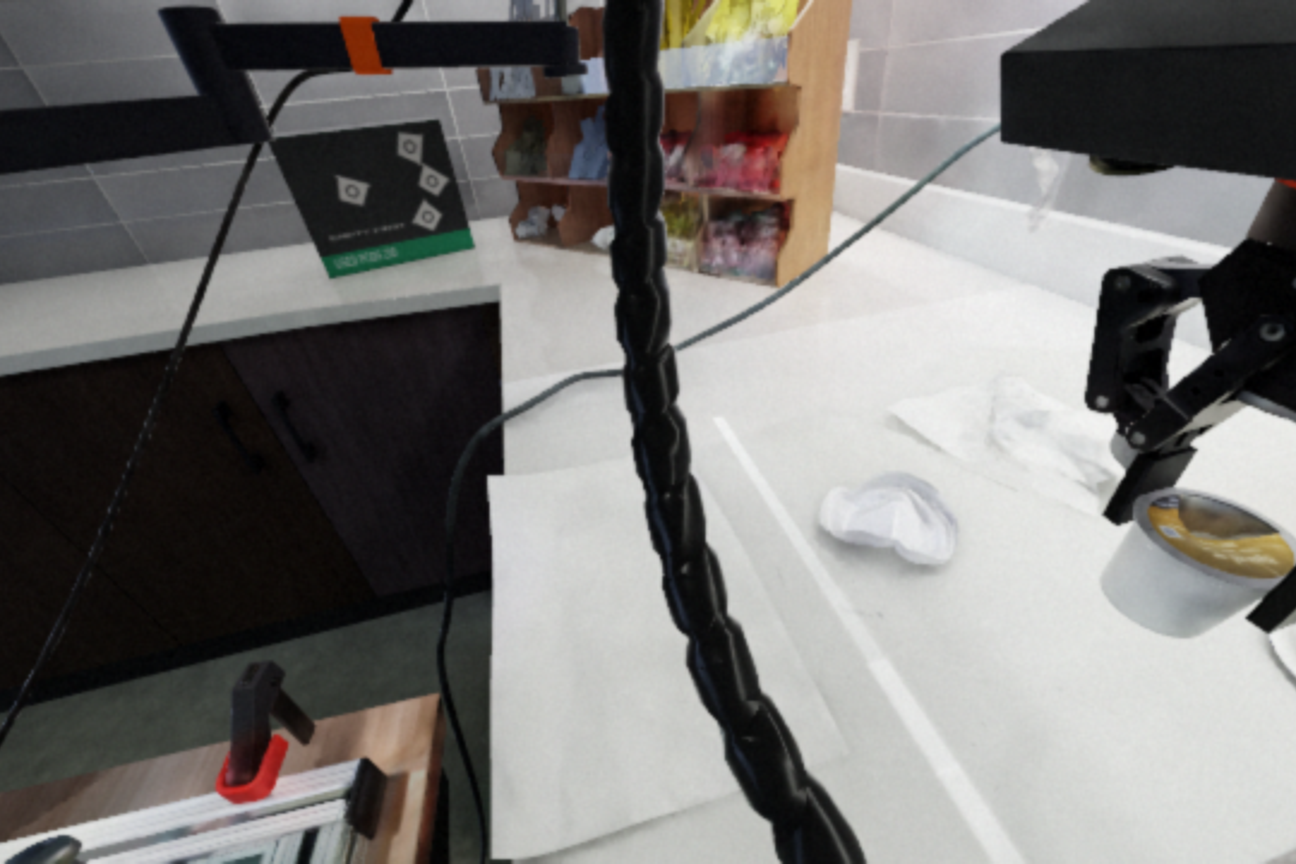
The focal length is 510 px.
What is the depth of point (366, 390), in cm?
102.1
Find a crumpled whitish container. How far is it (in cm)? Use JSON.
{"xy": [920, 529], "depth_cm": 37.4}
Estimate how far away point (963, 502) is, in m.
0.399
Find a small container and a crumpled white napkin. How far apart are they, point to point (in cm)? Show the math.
Small container: pixel (1146, 579), depth ≈ 20.2 cm
Crumpled white napkin: pixel (994, 433), depth ≈ 43.4 cm
Gap across the image ≈ 10.7 cm
Depth gap = 43.4 - 20.2 = 23.2 cm
Total distance = √(gap across the image² + depth gap²) = √(10.7² + 23.2²) = 25.5 cm
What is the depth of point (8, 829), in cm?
35.0
